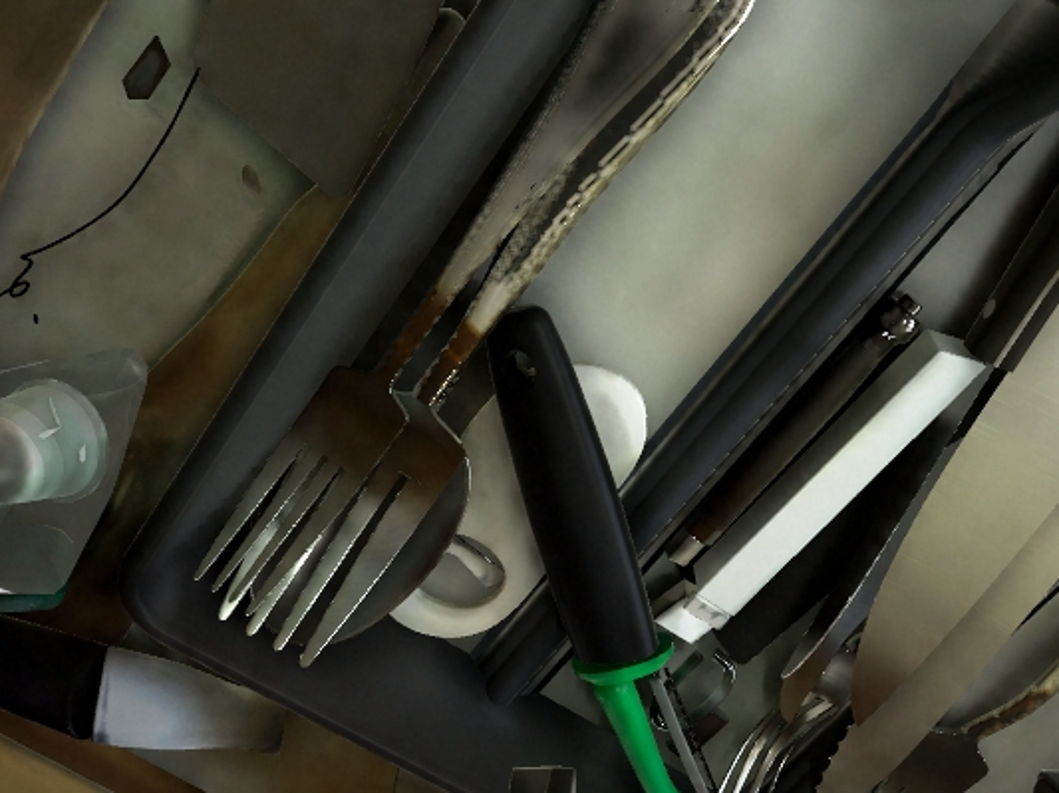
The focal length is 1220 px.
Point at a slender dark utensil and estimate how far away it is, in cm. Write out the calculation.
Pixel: (688, 541)
Edge pixels: (667, 557), (915, 299)
Apparent span = √((915 - 667)² + (557 - 299)²) = 358 px
Physical span ≈ 10.3 cm
Distance = focal length × physical span / apparent span = 1220 × 10.3 / 358 = 35.1 cm
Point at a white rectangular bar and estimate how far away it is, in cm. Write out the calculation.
Pixel: (847, 462)
Edge pixels: (672, 631), (963, 341)
Apparent span = √((963 - 672)² + (631 - 341)²) = 411 px
Physical span ≈ 11.9 cm
Distance = focal length × physical span / apparent span = 1220 × 11.9 / 411 = 35.3 cm
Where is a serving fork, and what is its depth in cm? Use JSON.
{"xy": [529, 243], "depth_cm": 30.9}
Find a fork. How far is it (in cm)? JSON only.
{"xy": [618, 52], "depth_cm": 29.3}
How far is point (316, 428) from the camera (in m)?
0.338
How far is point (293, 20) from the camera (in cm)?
30.0
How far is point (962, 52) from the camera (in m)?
0.302
